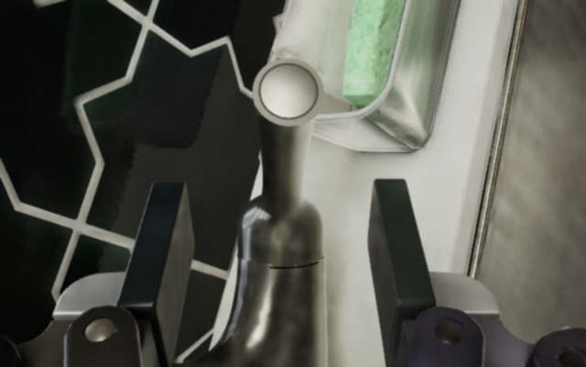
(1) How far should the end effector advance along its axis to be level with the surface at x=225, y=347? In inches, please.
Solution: Close to 1.3 inches.
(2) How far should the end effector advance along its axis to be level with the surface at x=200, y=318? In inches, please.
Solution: Close to 4.3 inches.
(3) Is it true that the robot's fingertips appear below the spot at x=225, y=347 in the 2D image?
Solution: No.
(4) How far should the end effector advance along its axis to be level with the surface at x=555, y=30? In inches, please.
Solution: Close to 8.7 inches.
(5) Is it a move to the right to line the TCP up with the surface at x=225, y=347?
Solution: no
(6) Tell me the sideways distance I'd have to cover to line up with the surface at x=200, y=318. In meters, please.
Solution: From here, 0.050 meters to the left.
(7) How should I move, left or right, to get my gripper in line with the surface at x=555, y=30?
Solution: Hmm, right.
